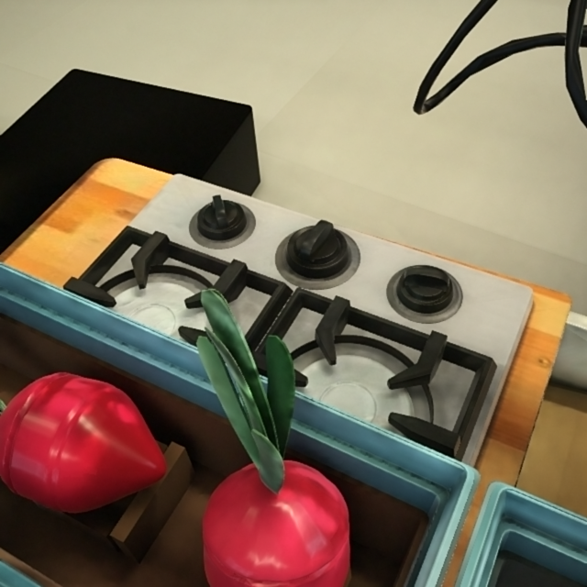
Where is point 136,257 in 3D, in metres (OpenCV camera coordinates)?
(-0.108, -0.025, 0.449)

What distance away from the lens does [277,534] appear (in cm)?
19.0

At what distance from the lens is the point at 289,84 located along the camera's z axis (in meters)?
1.61

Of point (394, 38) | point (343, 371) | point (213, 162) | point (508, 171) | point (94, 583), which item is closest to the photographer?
point (94, 583)

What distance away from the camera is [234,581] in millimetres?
193

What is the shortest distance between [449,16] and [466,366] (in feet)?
5.33

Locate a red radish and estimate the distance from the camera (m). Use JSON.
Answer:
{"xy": [307, 519], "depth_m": 0.194}

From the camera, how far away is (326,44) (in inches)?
67.63

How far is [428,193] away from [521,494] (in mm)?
1199

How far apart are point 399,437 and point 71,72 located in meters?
1.34

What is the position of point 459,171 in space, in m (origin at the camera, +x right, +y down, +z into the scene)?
(0.351, -0.257, 1.381)

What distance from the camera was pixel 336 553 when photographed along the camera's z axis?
196 mm

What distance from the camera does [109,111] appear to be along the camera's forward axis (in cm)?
125.7

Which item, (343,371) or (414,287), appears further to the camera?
(414,287)

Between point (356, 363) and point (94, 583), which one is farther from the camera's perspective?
point (356, 363)

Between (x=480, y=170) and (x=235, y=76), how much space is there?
26.30 inches

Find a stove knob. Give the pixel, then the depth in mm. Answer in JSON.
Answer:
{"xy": [222, 212], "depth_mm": 470}

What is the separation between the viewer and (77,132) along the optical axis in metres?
1.22

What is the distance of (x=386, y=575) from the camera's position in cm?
24.4
